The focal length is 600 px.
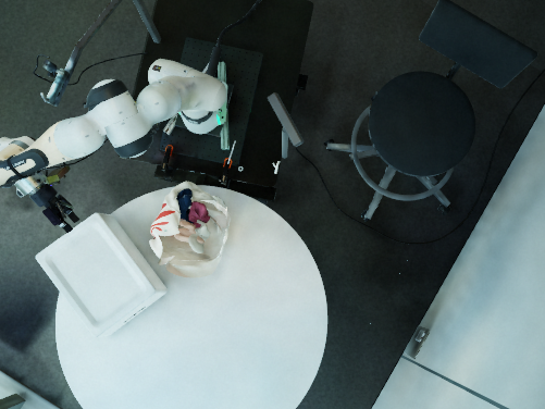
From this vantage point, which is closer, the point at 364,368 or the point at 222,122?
the point at 222,122

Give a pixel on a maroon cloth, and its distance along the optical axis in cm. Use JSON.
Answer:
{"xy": [199, 211], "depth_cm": 213.7}

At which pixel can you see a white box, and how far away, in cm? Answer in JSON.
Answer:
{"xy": [82, 263], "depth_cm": 211.1}

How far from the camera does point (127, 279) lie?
82.77 inches

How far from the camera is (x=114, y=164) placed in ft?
10.072

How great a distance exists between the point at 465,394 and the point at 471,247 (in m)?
1.079

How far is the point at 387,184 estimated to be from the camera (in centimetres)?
289.7

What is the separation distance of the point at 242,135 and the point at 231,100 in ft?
0.466

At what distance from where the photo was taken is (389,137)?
2.341 meters

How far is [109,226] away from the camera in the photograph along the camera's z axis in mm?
2125

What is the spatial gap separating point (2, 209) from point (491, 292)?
2.346 meters

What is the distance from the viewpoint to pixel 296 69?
2.322 m

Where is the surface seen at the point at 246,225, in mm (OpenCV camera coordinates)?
(-99, 81, 2277)

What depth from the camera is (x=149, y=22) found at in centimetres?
216.3

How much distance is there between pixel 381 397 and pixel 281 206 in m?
1.055

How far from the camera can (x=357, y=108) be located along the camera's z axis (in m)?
3.098

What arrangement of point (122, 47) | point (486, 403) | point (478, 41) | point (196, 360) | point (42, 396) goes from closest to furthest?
point (486, 403), point (478, 41), point (196, 360), point (42, 396), point (122, 47)

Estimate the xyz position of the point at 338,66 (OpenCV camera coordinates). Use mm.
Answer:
(348, -720, 3130)

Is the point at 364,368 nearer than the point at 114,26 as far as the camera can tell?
Yes
